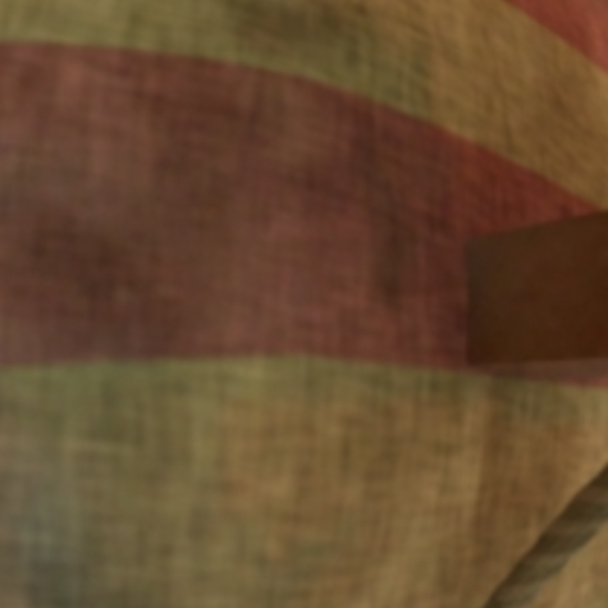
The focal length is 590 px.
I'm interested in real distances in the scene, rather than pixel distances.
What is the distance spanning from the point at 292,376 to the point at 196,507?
0.04 m

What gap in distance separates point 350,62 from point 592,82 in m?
0.15

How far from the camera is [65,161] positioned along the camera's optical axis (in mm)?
107

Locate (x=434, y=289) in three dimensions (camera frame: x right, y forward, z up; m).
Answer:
(0.035, 0.157, 0.005)

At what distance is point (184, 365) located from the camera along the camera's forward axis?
115mm

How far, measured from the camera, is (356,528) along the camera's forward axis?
13.4 cm

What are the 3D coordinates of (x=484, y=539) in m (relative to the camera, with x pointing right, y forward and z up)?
(0.056, 0.161, -0.065)

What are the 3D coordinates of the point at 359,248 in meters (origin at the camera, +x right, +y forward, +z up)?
(0.013, 0.143, 0.013)

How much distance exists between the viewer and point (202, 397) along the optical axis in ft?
0.38

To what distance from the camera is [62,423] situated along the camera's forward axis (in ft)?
0.33

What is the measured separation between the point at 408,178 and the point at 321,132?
28 mm

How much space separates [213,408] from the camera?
11.7 cm

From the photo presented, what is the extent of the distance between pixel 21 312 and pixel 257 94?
73 mm

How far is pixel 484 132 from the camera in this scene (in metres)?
0.18

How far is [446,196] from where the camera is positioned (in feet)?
0.54

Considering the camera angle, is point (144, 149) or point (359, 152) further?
point (359, 152)

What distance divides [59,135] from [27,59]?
0.02 metres

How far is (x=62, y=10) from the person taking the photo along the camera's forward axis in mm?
111

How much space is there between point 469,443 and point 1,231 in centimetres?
12.8
